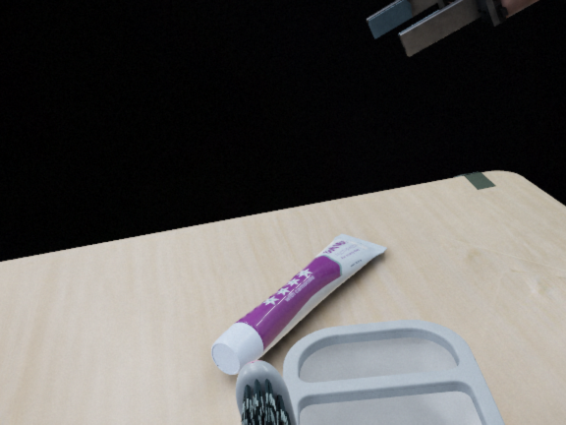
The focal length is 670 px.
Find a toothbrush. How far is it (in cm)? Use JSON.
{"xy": [267, 389], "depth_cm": 16.0}
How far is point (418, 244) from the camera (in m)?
0.587
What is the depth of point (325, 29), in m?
1.576
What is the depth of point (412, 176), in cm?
174.8
